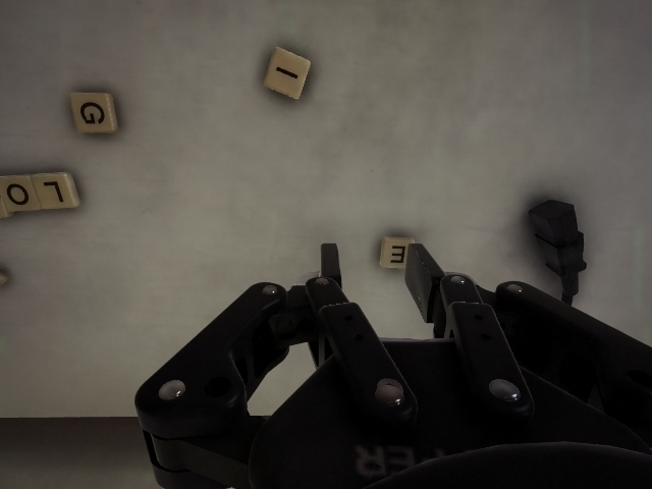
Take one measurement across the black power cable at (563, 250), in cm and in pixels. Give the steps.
True size ≈ 6.2 cm
Edges: (548, 199), (577, 292)
Size in pixels = √((577 - 548)² + (292 - 199)²) = 97 px
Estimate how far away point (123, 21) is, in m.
0.171
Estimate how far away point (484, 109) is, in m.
0.193
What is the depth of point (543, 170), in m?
0.207
